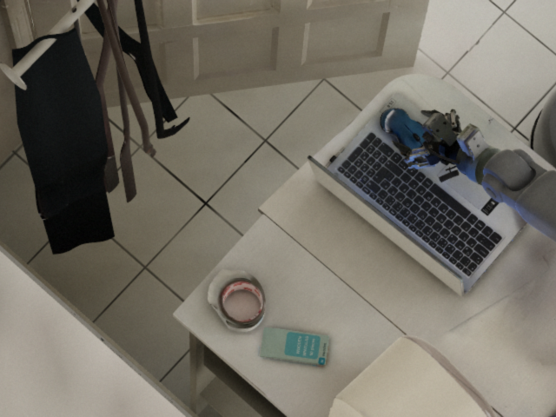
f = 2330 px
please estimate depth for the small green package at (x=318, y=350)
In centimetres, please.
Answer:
440
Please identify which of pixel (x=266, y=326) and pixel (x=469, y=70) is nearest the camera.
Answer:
pixel (x=266, y=326)
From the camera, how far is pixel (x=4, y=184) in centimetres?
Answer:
530
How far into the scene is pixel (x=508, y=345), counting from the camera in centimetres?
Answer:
443
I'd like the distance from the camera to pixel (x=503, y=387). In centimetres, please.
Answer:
440
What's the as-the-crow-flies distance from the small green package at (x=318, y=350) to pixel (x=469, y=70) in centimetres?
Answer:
121
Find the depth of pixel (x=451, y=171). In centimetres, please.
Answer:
451
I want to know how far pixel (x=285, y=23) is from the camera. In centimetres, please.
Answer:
498
